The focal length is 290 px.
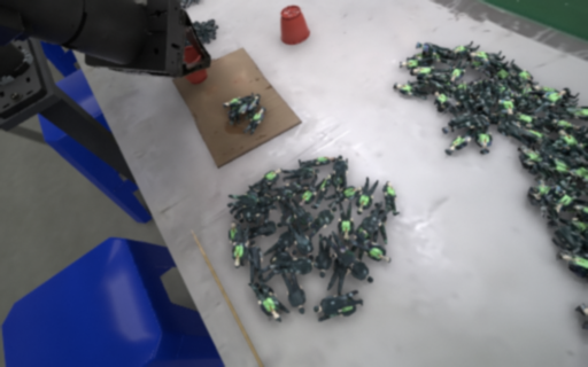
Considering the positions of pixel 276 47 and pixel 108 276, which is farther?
pixel 108 276

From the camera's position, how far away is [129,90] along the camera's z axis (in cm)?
39.0

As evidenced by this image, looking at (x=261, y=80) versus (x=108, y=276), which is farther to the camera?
(x=108, y=276)

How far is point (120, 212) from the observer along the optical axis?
121.4 cm

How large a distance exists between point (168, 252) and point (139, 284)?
17.5cm

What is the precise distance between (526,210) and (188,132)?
0.32 m

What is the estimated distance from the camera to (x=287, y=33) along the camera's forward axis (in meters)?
0.36

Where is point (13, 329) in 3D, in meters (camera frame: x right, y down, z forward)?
(-0.537, 0.280, 0.558)

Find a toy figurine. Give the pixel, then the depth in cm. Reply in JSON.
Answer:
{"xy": [408, 88], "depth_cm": 29.2}

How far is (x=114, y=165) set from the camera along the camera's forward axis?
644 millimetres

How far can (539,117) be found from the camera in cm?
25.0

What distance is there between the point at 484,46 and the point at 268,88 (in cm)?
23.5

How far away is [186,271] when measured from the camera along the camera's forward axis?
0.25 m

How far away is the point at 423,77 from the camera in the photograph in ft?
0.92

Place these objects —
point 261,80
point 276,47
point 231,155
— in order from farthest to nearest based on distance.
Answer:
1. point 276,47
2. point 261,80
3. point 231,155

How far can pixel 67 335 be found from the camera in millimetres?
533

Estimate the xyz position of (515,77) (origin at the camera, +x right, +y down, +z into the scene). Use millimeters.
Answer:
(205, -99, 271)

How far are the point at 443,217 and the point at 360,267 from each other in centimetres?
8.0

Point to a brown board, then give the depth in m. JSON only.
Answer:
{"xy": [227, 85], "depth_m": 0.352}
